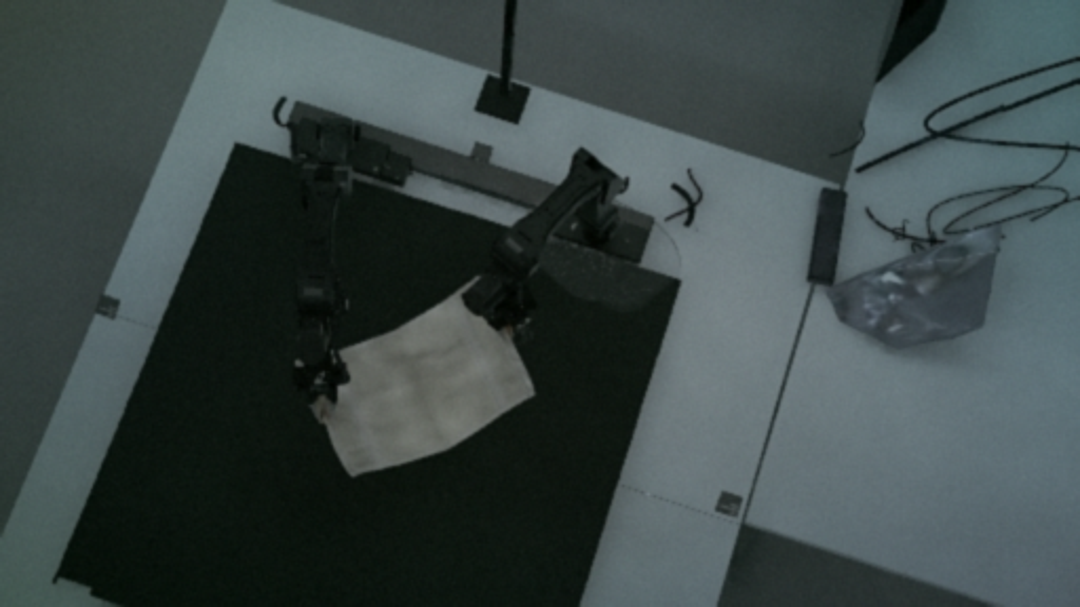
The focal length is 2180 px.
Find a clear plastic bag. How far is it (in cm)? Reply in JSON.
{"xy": [585, 270], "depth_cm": 451.7}
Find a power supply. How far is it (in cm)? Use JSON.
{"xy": [821, 262], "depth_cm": 454.3}
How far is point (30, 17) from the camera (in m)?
5.49
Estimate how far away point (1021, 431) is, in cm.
447.9
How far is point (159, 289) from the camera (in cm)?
449.7
